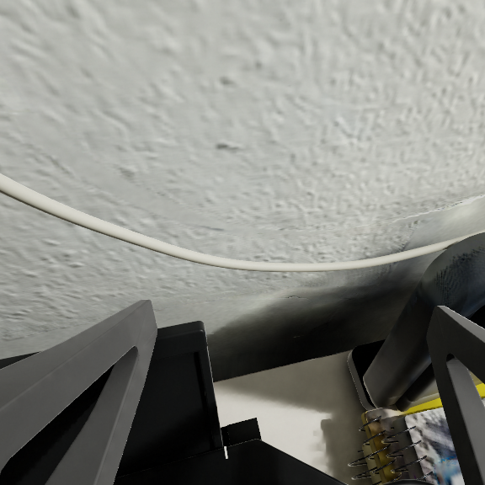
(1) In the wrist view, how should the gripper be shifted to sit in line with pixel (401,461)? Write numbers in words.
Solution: eight centimetres to the right and eighteen centimetres down
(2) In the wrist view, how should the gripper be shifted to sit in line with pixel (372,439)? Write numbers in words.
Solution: six centimetres to the right and seventeen centimetres down
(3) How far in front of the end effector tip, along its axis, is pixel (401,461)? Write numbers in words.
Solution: five centimetres
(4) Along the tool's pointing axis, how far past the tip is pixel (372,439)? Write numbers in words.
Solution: six centimetres
